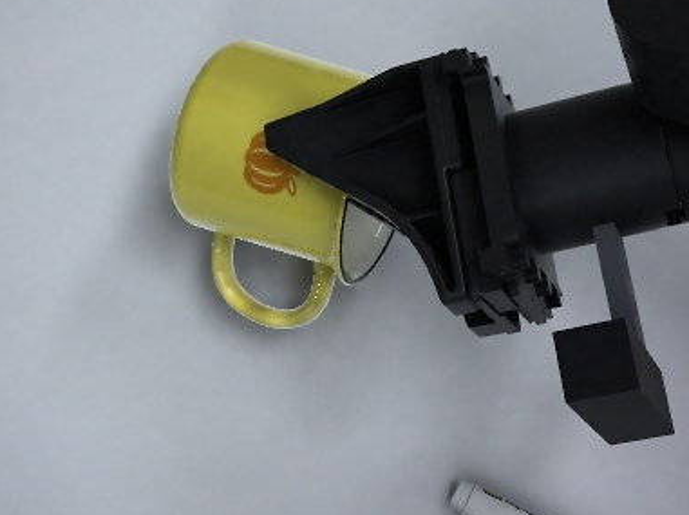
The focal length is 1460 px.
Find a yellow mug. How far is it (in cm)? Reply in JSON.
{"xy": [351, 241], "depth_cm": 67.1}
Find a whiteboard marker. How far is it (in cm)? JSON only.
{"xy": [485, 506], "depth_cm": 64.2}
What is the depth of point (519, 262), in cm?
53.1
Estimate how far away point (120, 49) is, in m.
0.756
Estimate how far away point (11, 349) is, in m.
0.695
